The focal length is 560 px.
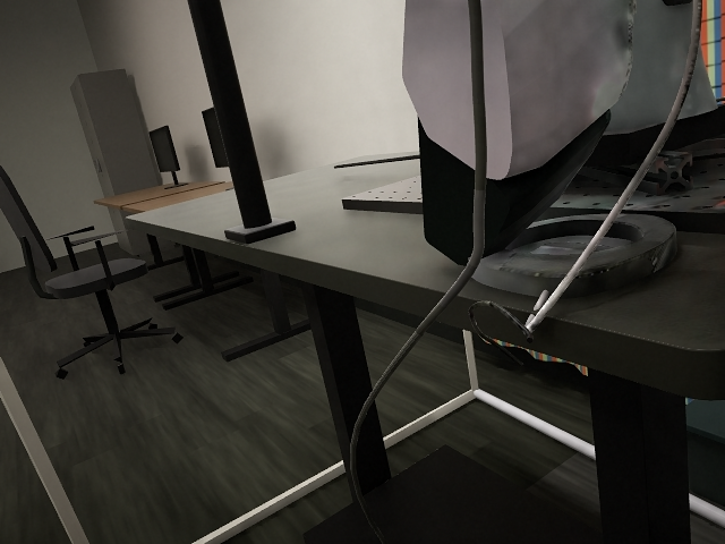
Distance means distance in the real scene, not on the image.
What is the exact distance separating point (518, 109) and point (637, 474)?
0.473 metres

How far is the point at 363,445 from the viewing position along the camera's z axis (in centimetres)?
121.8

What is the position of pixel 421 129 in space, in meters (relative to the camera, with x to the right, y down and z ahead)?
(0.037, -0.088, 0.342)

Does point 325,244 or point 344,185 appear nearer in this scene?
point 325,244

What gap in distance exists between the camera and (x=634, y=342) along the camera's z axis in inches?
9.11

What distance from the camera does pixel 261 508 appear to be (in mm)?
1523

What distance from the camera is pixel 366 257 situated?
43.8cm

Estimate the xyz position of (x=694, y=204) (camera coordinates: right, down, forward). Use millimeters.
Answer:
(212, -43, 354)

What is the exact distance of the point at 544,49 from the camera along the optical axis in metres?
0.269

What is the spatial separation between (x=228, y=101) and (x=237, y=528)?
1.264 meters

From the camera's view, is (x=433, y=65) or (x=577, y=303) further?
(x=433, y=65)

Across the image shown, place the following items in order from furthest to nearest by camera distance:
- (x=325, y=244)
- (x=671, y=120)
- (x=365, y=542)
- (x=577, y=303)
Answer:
1. (x=365, y=542)
2. (x=325, y=244)
3. (x=577, y=303)
4. (x=671, y=120)

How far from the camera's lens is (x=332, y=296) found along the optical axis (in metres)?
1.125

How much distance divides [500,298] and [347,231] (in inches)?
10.62

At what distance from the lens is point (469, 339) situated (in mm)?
1852

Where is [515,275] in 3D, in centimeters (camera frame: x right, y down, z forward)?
(8.2, 0.2, 29.8)

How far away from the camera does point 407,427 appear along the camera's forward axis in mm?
1768

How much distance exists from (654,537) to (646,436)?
128 millimetres

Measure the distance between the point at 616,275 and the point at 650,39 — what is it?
24.5 cm

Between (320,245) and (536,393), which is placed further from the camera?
(536,393)

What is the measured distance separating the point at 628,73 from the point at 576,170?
0.188 ft

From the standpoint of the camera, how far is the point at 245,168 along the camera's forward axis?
0.590 m

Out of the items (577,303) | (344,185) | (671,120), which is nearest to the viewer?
(671,120)
